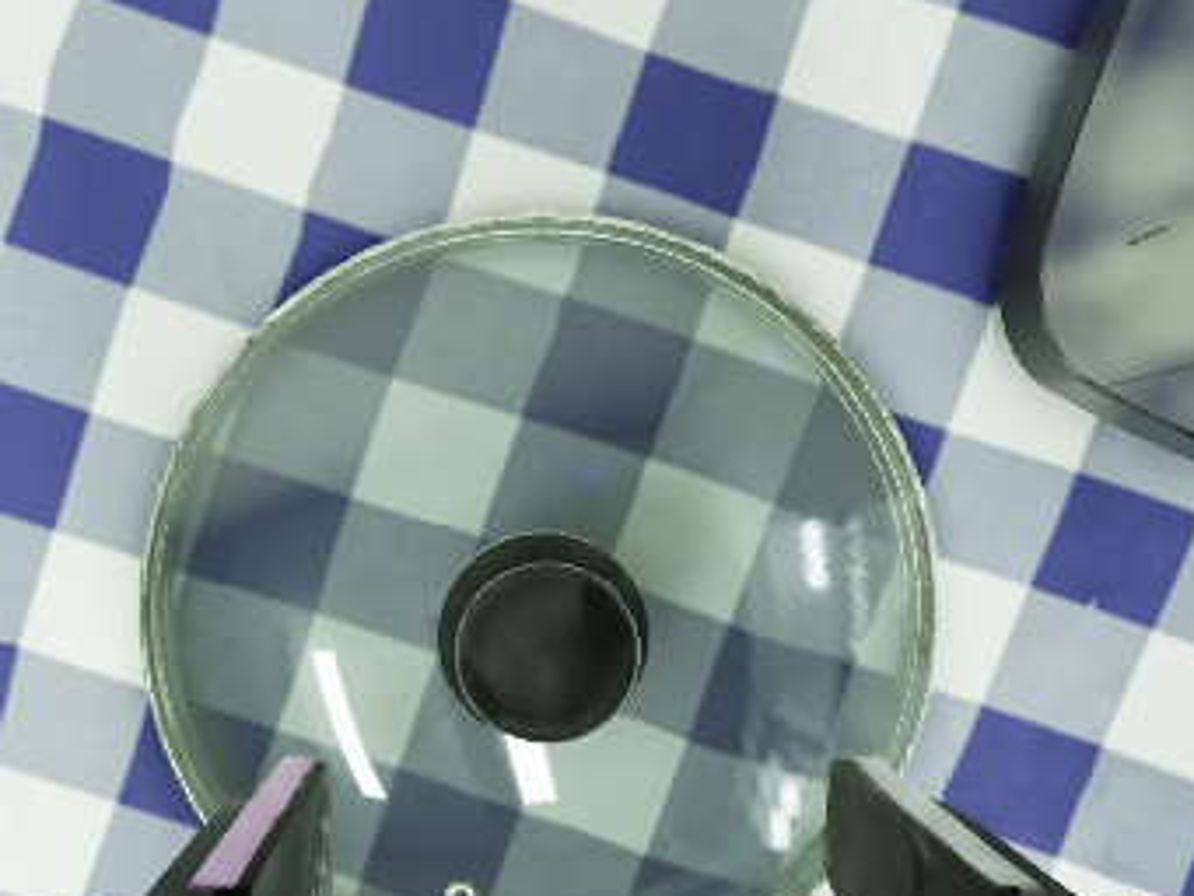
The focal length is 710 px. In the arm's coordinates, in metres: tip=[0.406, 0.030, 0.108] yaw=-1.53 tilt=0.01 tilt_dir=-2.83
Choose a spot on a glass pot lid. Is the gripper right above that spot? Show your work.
Glass pot lid: at (561, 708)
Where the gripper would land: (552, 691)
Error right in the picture ≈ 0.003 m
Error up in the picture ≈ -0.005 m
Picture right, in the arm's axes = (cos(yaw), sin(yaw)) = (cos(-1.53), sin(-1.53)) = (0.041, -0.999)
Picture up, in the arm's axes = (-sin(yaw), cos(yaw)) = (0.999, 0.041)
Move = error right × picture right + error up × picture up = 0.003 × (0.041, -0.999) + (-0.005) × (0.999, 0.041) = (-0.005, -0.003) m
Goal = tip + move = (0.406, 0.030) + (-0.005, -0.003) = (0.401, 0.027) m
Length of the move = √((-0.005)² + (-0.003)²) = 0.006 m
Lined up (within 0.02 m)? 0.006 < 0.02, so yes
